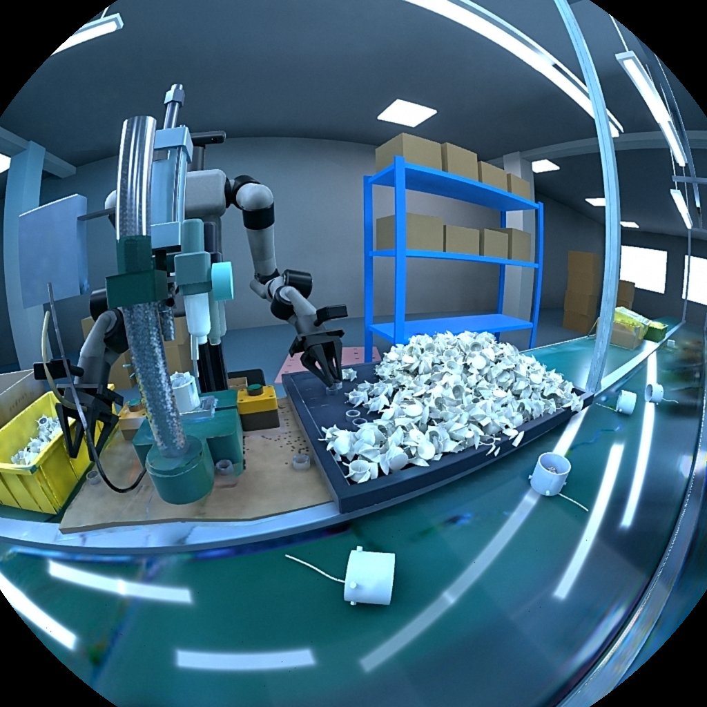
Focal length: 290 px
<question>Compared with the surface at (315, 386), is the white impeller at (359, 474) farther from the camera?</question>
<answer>No</answer>
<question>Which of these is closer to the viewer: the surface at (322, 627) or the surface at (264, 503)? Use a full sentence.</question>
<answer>Between the surface at (322, 627) and the surface at (264, 503), the one that comes first in depth is the surface at (322, 627).</answer>
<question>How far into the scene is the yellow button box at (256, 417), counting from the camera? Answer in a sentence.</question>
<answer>The distance from the camera to the yellow button box at (256, 417) comes out to 46.7cm.</answer>
